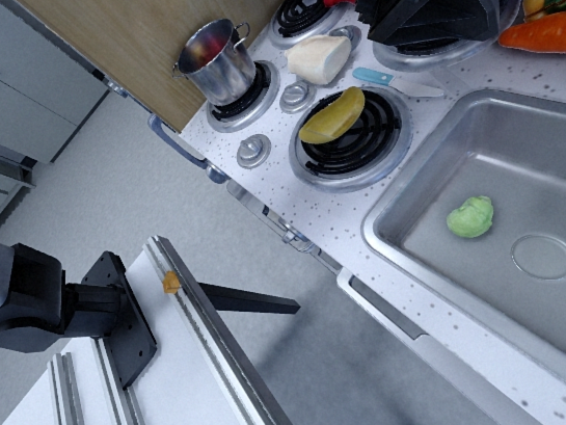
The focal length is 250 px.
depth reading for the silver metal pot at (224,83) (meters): 0.332
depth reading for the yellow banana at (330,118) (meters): 0.239
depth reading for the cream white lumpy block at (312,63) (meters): 0.300
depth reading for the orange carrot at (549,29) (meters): 0.209
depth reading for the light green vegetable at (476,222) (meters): 0.233
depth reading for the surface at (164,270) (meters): 0.312
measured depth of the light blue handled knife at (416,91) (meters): 0.261
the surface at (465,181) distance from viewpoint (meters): 0.277
